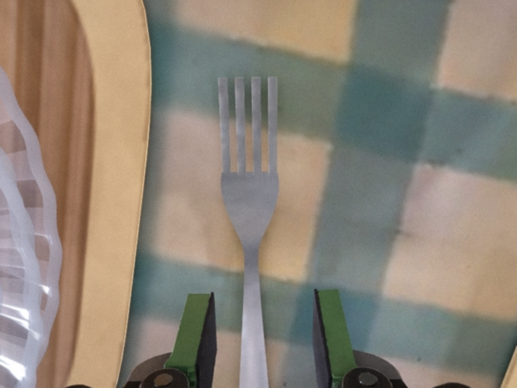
the silver fork at <248, 211> depth along approach from the jaw tips = 1.9 cm
the spot at <109, 195> depth along approach from the jaw tips = 1.9 cm
the spot at <118, 113> depth along approach from the jaw tips = 1.9 cm
the spot at <260, 380> depth along approach from the jaw tips = 1.8 cm
sideways and up-down end effector shift to the silver fork at <248, 211> = 0.6 cm left, 3.6 cm up
the spot at <118, 113> left-right offset from the fingertips = 5.2 cm left
